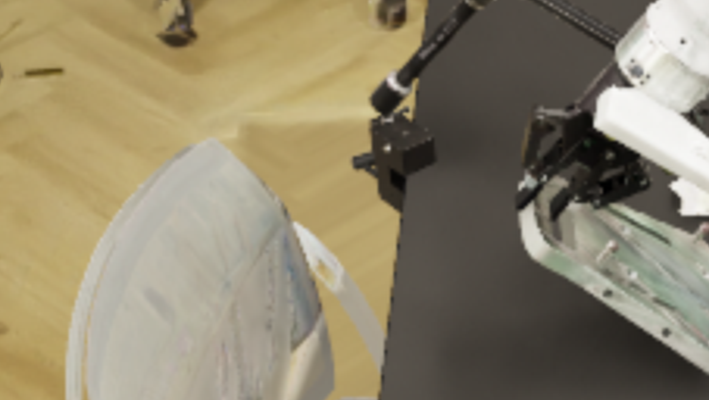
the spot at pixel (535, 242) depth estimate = 2.12 meters
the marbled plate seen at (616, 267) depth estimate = 2.16 meters
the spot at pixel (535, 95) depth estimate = 2.66 meters
